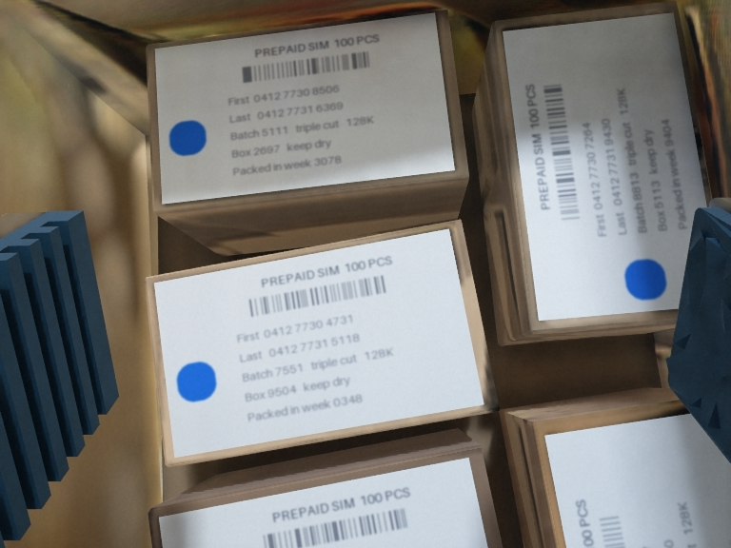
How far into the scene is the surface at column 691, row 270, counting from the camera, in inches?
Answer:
2.8 inches
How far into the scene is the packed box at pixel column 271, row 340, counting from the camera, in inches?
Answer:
6.4 inches
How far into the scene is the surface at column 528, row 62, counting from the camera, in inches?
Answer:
6.6 inches
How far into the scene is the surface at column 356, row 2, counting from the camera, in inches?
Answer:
6.5 inches
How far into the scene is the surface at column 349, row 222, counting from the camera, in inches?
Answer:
7.8 inches
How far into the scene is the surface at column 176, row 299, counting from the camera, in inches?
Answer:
6.5 inches
